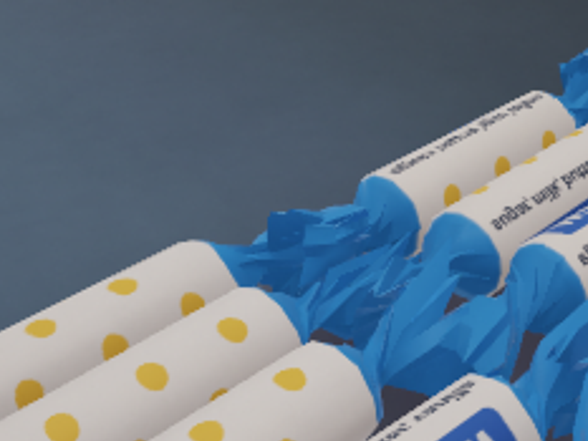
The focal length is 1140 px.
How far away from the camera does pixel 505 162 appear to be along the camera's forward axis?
15.4 cm

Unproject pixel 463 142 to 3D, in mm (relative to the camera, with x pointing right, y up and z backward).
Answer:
(23, 11, -153)

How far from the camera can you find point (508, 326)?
123 mm

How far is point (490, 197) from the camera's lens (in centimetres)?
13.9

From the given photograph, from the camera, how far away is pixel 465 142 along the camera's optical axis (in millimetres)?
153

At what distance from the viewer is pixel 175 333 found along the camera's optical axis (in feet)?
0.389

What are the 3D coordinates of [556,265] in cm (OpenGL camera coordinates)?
(3.0, -0.5, -12.7)

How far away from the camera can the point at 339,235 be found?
13.7 centimetres

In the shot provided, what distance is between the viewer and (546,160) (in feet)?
0.481

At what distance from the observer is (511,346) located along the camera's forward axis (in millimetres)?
121

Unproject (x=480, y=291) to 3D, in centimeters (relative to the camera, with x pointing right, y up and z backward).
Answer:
(2.3, -0.9, -13.8)

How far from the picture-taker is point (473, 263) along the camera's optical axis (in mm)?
135
